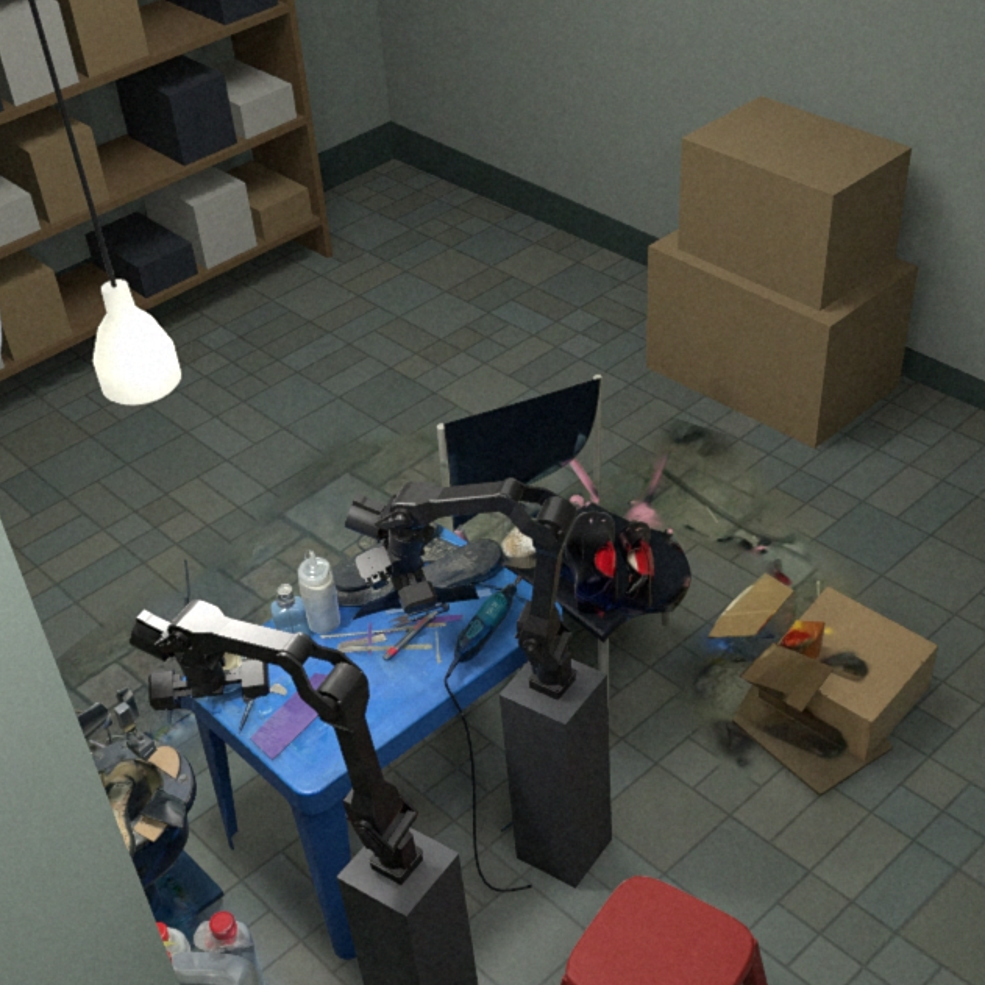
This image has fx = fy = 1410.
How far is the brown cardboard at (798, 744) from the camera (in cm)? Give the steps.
True span ≈ 28.2 cm
Edge pixels: (733, 719), (859, 769)
Span in the image = √((859 − 733)² + (769 − 719)²) = 136 px
Distance = focal length × true span / span in the image = 1410 × 28.2 / 136 = 292.4 cm
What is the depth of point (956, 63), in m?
3.366
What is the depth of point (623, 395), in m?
4.004
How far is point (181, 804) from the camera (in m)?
2.499
